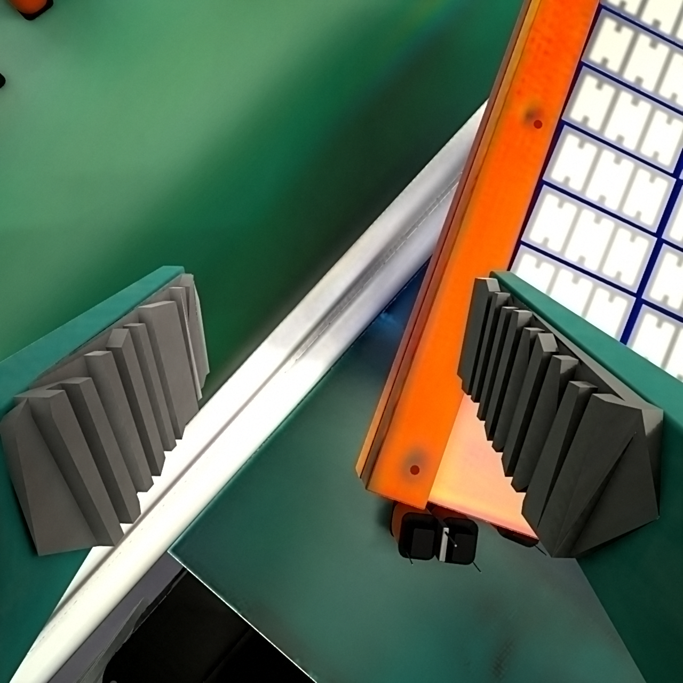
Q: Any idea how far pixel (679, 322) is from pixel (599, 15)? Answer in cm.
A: about 10.7 cm
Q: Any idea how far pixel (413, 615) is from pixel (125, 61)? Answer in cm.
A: about 46.9 cm
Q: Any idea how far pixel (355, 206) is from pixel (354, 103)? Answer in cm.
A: about 8.2 cm
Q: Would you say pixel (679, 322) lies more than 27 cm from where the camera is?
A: no
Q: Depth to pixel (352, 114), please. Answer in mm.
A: about 289 mm
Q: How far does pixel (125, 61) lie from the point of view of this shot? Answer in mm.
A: about 278 mm
